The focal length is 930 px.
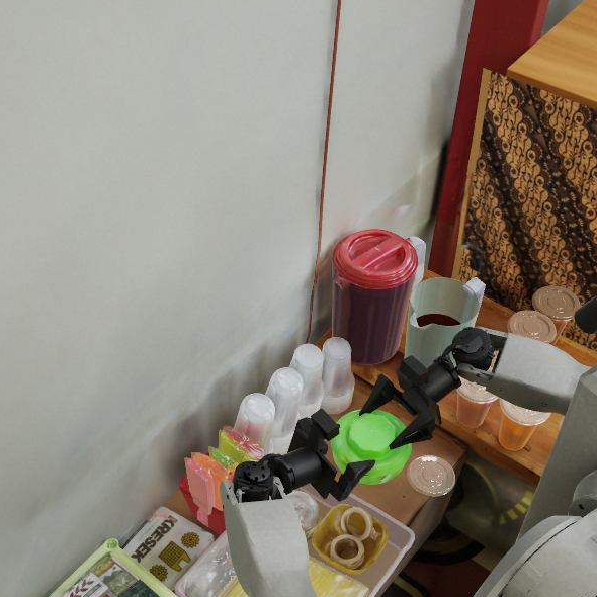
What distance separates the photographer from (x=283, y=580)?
50.46 inches

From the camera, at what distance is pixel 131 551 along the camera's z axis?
1.705 meters

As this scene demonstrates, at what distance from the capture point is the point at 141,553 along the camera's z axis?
5.591ft

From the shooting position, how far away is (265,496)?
1.409 metres

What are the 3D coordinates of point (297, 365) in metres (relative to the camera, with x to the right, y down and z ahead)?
(-0.002, 0.129, 1.786)

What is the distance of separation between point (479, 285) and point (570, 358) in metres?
0.333

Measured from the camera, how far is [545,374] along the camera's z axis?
5.140 ft

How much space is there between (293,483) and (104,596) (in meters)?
0.430

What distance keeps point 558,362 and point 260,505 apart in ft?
1.853

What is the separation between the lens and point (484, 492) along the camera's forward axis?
220.2 centimetres

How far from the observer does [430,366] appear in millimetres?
1607

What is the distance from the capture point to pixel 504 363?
5.192 ft

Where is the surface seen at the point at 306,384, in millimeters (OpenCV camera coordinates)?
(14, 166, 1810)
